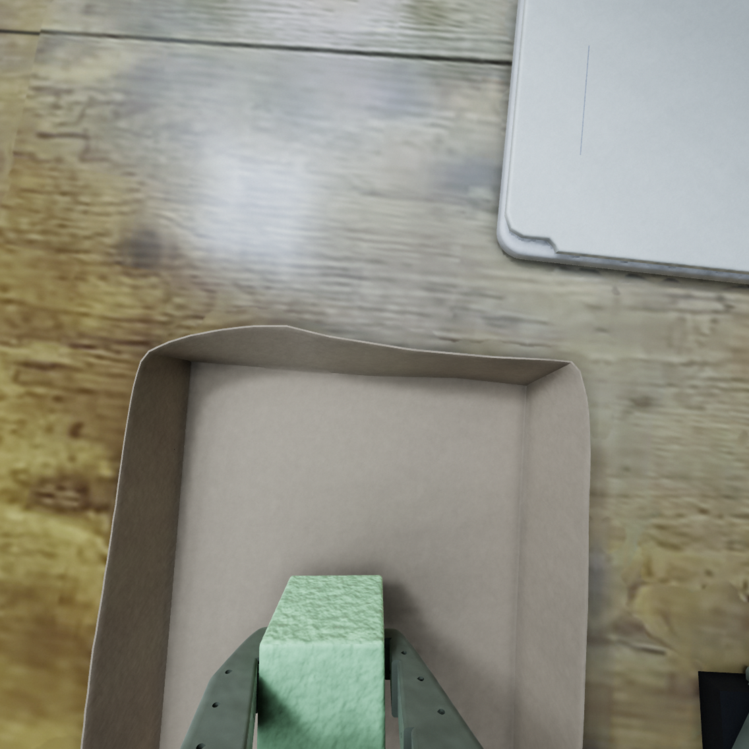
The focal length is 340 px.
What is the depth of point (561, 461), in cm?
12.8
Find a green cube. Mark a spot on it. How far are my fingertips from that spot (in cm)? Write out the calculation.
Where the fingertips would meet: at (335, 632), depth ≈ 11.2 cm
Green cube: at (331, 626), depth ≈ 9.6 cm
Ahead = object depth - fingertip depth = 9.6 - 11.2 = -1.6 cm
Right of the fingertips ≈ 0.1 cm
Down from the fingertips ≈ -1.5 cm
Total distance = √(ahead² + right² + down²) = √((-1.6)² + 0.1² + (-1.5)²) = 2.2 cm
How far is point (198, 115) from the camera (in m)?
0.167
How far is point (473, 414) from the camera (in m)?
0.147
